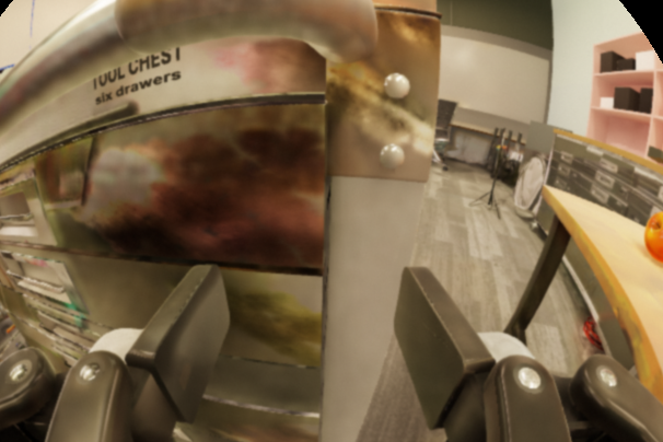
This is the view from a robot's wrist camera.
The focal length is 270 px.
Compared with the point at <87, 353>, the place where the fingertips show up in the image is higher.
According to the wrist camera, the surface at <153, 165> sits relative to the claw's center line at 4cm up.
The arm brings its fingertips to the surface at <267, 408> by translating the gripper 4cm left, 18cm down and 8cm forward.
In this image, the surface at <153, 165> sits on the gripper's left.
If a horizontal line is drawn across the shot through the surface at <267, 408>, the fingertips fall above it.
